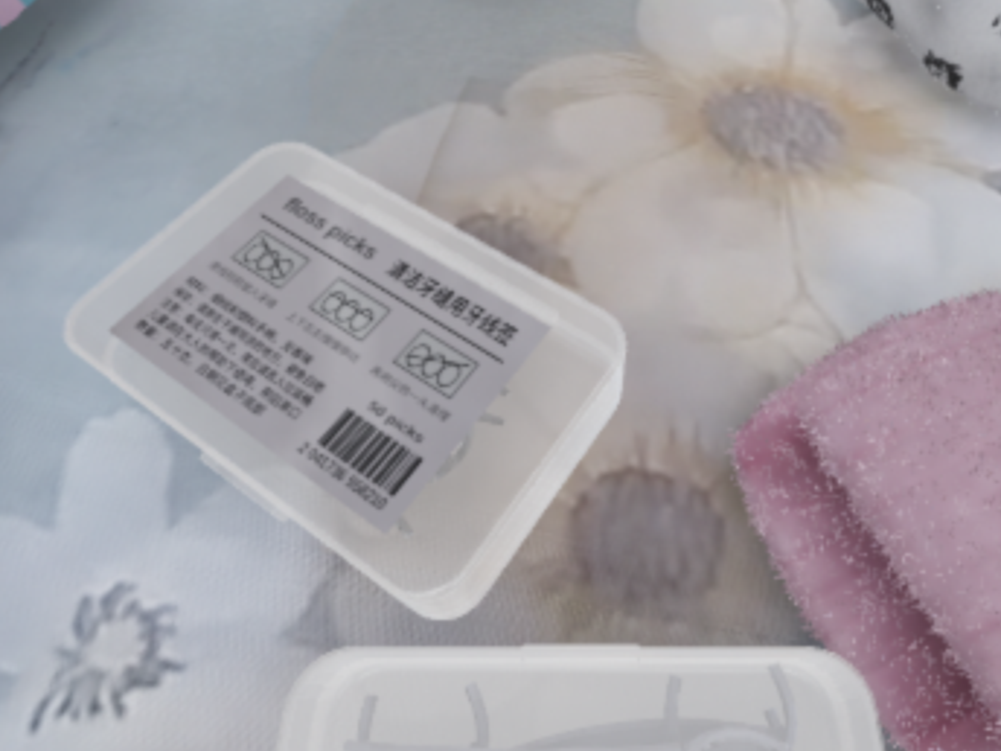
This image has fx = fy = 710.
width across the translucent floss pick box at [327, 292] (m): 0.059
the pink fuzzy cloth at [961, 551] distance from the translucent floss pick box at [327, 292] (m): 0.110
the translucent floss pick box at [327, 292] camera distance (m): 0.128
